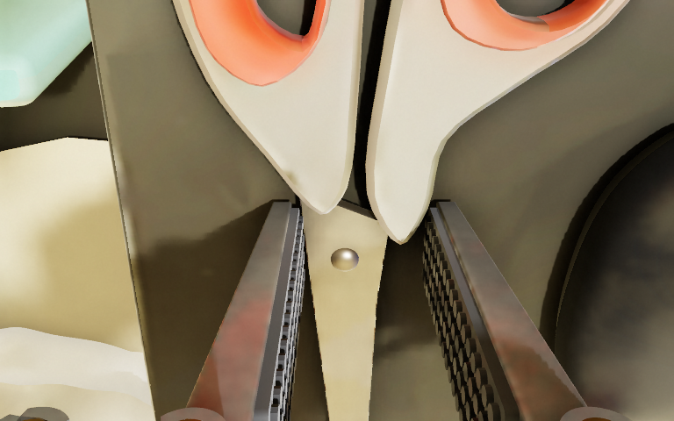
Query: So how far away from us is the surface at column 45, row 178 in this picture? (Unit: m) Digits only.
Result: 0.302
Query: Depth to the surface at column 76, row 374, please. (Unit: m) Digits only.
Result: 0.339
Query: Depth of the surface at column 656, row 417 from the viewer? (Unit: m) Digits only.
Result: 0.153
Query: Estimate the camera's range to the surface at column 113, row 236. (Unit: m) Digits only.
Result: 0.322
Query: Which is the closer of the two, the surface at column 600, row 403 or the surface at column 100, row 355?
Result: surface at column 600, row 403
